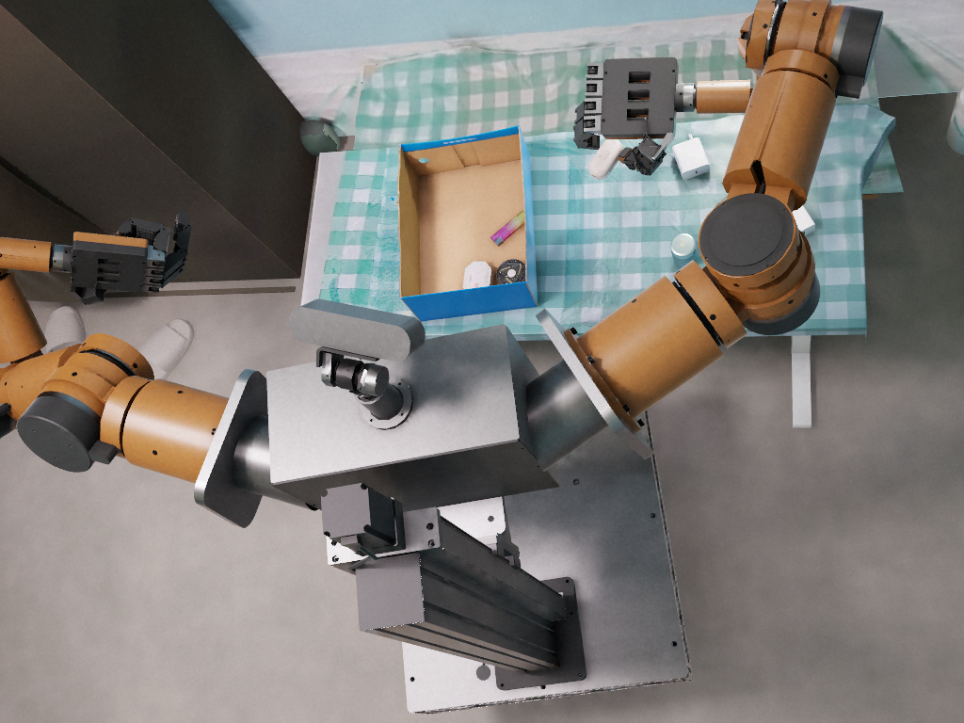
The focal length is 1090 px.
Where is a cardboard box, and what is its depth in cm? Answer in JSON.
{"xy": [442, 218], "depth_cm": 208.5}
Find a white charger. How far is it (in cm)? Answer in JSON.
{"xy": [691, 160], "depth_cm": 196.2}
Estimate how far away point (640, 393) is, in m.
1.41
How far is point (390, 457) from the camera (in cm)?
138.4
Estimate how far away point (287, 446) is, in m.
1.43
